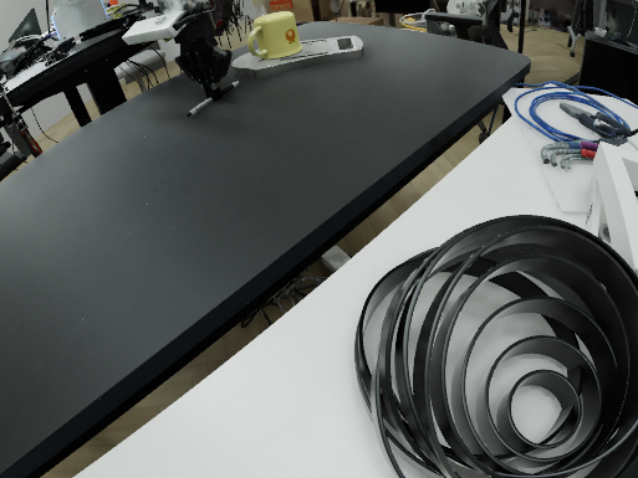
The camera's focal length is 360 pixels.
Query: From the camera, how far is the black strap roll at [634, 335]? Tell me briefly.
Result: Estimated at 17.9 centimetres.
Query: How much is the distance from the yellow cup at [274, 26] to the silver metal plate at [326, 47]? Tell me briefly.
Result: roughly 12.1 centimetres
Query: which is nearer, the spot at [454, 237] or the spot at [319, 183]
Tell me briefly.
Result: The spot at [454, 237] is nearer.
